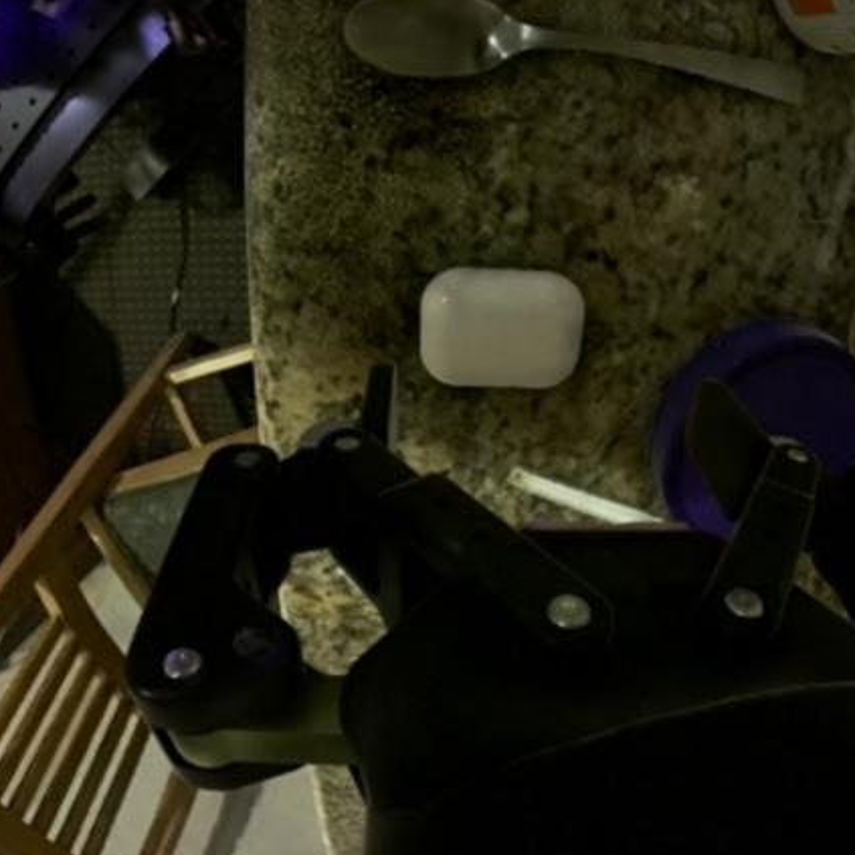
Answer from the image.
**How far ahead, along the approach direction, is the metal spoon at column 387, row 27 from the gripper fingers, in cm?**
5.8 centimeters.

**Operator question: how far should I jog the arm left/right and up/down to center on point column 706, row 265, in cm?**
7.8 centimeters to the right, then 1.9 centimeters up.

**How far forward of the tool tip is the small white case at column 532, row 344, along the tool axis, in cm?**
4.8 centimeters.

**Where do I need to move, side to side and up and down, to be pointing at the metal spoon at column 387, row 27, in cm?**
4.7 centimeters to the left, then 10.1 centimeters up.

